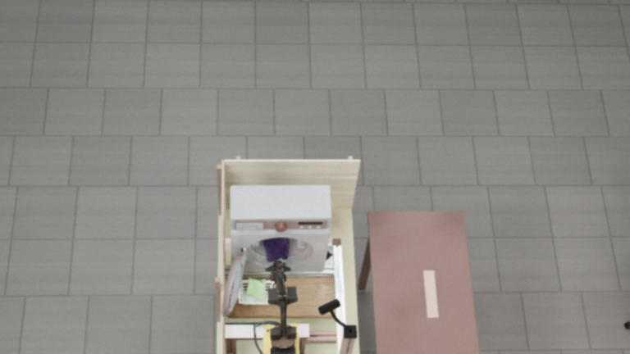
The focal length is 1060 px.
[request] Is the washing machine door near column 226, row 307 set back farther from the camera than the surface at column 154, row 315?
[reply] No
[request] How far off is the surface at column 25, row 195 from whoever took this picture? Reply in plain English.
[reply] It's 5.41 m away.
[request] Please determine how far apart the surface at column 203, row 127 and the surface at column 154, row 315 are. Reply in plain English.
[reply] My estimate is 1.09 m.
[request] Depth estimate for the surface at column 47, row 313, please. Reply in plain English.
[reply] It's about 5.10 m away.
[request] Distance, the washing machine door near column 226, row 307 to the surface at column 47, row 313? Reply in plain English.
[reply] approx 1.49 m
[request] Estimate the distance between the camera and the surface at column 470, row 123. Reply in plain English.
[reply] Its depth is about 5.78 m.
